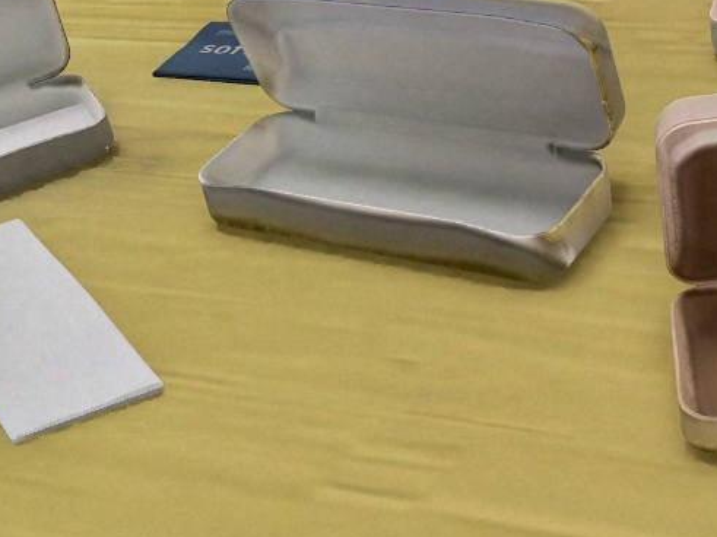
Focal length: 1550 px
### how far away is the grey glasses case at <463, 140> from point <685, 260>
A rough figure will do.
About 13 cm

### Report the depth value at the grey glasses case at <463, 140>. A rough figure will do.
About 60 cm

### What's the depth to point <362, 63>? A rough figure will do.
About 63 cm

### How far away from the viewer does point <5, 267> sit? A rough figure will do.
About 62 cm

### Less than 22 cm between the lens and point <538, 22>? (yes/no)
No

